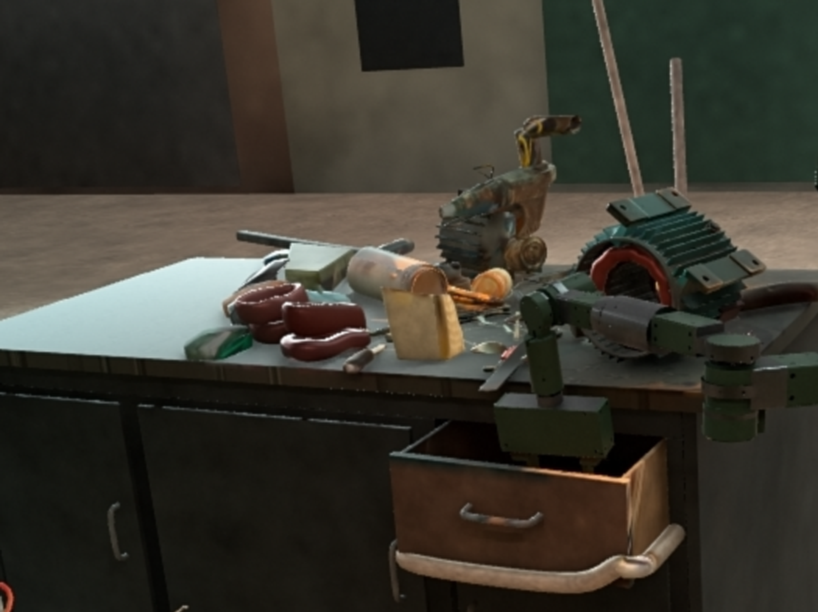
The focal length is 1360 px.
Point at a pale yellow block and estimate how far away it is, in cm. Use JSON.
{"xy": [424, 335], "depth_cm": 211.0}
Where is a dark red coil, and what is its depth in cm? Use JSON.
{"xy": [257, 309], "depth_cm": 226.8}
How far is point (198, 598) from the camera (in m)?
2.408
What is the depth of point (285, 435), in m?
2.203
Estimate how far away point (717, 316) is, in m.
2.018
